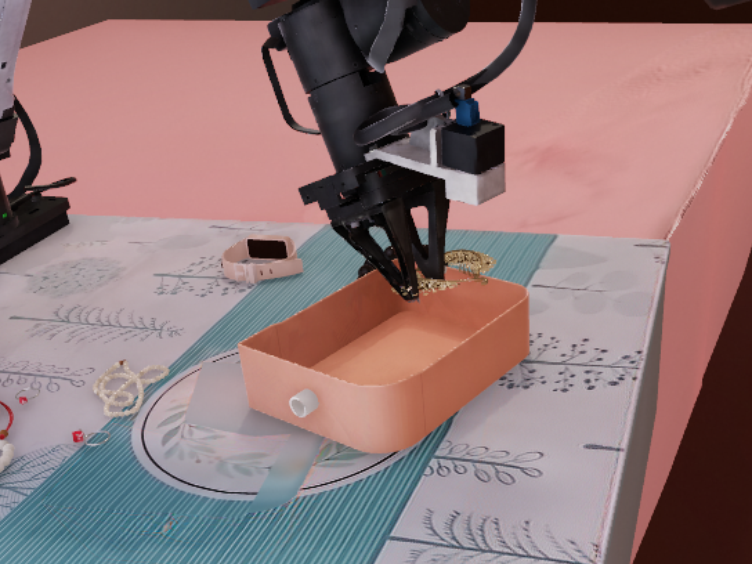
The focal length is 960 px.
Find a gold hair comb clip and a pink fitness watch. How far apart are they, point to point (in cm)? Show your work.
Gold hair comb clip: at (481, 263), depth ≈ 70.0 cm
Pink fitness watch: at (277, 268), depth ≈ 88.3 cm
Offset in the image plane ≈ 18.2 cm
Depth offset = 88.3 − 70.0 = 18.3 cm
Straight-line distance = √(offset in the image plane² + depth offset²) = √(18.2² + 18.3²) = 25.8 cm
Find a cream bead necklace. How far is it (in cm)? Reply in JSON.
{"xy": [104, 379], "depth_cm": 73.3}
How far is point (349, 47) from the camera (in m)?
0.63
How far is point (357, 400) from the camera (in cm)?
61.3
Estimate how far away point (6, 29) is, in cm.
80.2
